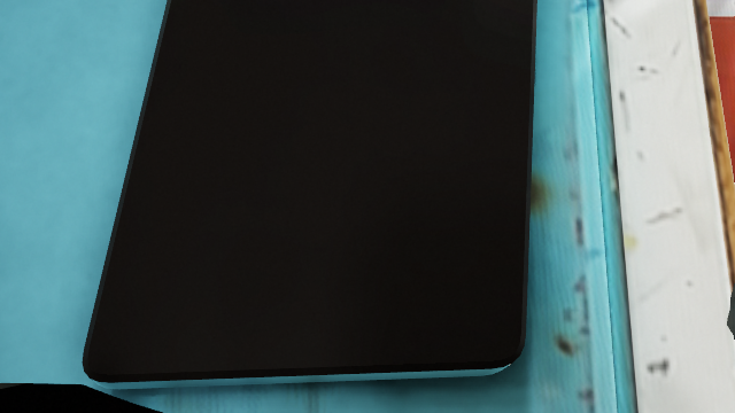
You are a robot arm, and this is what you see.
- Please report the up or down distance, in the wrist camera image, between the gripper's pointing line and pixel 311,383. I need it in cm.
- 3.8 centimetres down
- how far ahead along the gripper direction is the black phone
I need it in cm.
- approx. 5.3 centimetres
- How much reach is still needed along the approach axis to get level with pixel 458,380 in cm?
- approx. 4.1 centimetres
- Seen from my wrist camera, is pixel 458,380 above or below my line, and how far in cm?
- 3.8 centimetres down
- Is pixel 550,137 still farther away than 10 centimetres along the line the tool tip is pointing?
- no
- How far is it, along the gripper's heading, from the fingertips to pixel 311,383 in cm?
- approx. 4.0 centimetres
